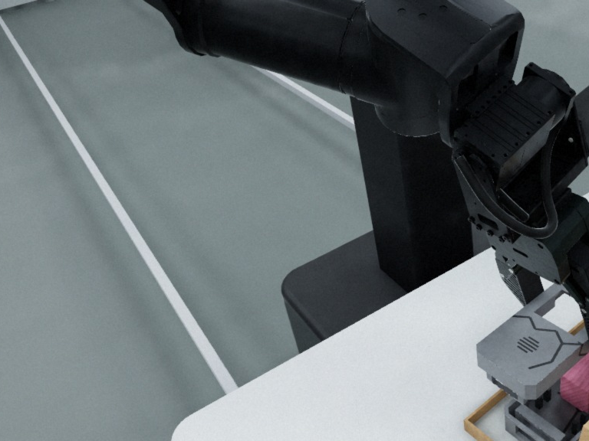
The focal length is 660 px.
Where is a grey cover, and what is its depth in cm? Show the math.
Pixel: (507, 351)
Endpoints: (512, 315), (561, 377)
Span in pixels = sqrt((561 - 512)^2 + (377 - 315)^2) = 79 px
Real span: about 7.7 cm
Depth = focal length * real span / span in pixels = 660 * 7.7 / 79 = 64.3 cm
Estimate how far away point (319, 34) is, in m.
0.494
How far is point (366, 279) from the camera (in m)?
1.504
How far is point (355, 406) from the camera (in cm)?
70.2
